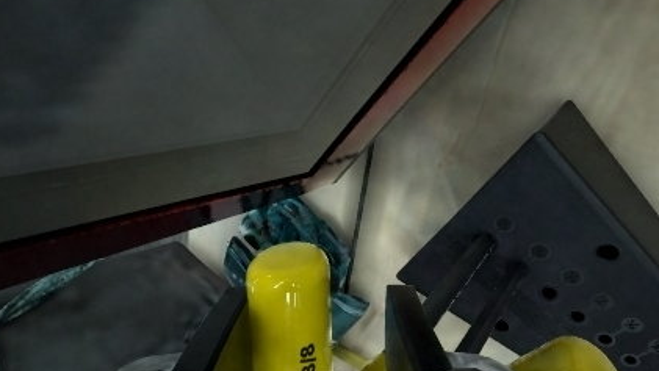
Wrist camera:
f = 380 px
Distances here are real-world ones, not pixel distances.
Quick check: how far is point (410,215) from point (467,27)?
14.3 centimetres
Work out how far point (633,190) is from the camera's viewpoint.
20.0 centimetres
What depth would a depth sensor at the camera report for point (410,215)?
29.6 centimetres
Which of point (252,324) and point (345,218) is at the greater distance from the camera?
Point (345,218)
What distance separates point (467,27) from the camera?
19.9 centimetres
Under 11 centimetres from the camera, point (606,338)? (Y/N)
N
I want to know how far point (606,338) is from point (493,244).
7.9 centimetres
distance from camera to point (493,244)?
21.6 centimetres
